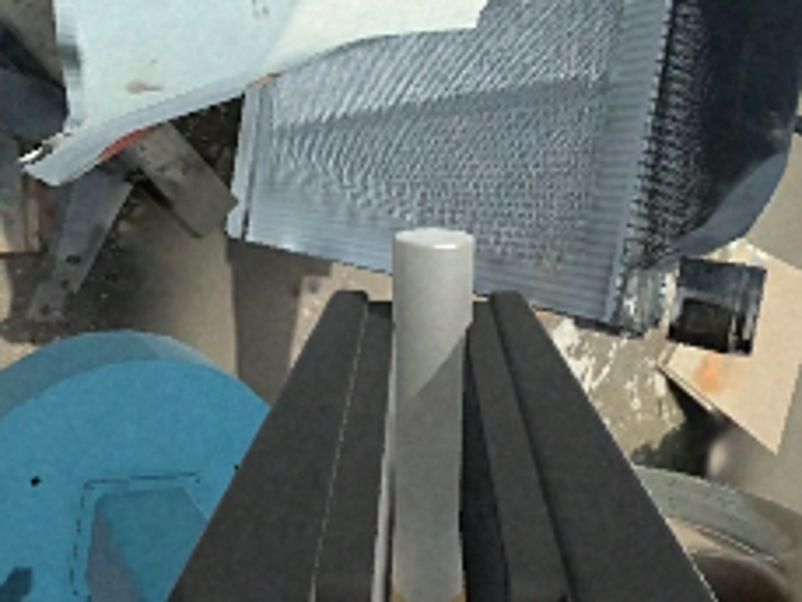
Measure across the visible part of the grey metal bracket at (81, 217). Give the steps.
Actual size ~ 20.7 cm
Opposite edges: (49, 281), (104, 174)
Size in pixels = sqrt((104 - 49)**2 + (281 - 174)**2) = 120 px
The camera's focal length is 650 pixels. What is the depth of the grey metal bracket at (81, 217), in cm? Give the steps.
Depth = focal length * actual size / size in pixels = 650 * 20.7 / 120 = 112.1 cm
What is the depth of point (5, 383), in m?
1.02
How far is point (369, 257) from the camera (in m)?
0.89
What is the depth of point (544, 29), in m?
0.67
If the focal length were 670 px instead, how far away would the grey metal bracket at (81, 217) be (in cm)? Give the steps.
Depth = focal length * actual size / size in pixels = 670 * 20.7 / 120 = 115.6 cm
